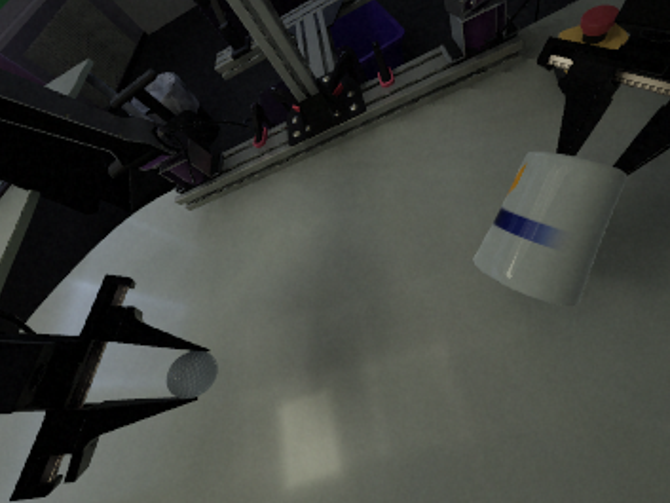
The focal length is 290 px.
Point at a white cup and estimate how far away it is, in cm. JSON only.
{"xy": [551, 192], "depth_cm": 19.8}
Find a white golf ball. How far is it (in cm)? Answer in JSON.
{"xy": [186, 382], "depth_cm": 26.8}
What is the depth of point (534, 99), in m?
0.451
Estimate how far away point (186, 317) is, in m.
0.506
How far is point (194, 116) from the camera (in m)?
1.459
